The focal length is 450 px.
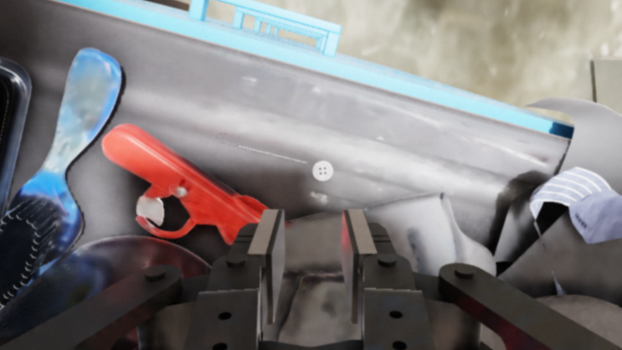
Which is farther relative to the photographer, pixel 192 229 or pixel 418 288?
pixel 192 229

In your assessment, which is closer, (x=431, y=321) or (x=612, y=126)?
(x=431, y=321)

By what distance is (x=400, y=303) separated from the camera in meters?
0.09

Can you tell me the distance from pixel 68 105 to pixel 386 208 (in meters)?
0.17

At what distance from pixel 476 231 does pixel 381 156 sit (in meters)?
0.07

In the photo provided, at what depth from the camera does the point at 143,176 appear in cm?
23.1

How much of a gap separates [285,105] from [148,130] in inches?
2.89

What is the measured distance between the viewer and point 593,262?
22.6 cm

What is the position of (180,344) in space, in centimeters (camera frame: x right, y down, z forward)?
(-3.1, 4.1, 10.9)

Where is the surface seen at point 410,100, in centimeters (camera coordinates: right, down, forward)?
(5.5, -4.1, 24.0)

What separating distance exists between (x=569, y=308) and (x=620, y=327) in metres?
0.03

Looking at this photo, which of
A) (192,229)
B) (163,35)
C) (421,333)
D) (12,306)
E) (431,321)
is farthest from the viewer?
(192,229)

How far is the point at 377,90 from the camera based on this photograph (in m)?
0.24

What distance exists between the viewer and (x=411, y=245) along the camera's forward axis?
0.792 ft

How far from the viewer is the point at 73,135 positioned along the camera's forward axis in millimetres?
228

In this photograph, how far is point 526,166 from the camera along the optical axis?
0.25 m

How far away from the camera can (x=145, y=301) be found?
3.88 inches
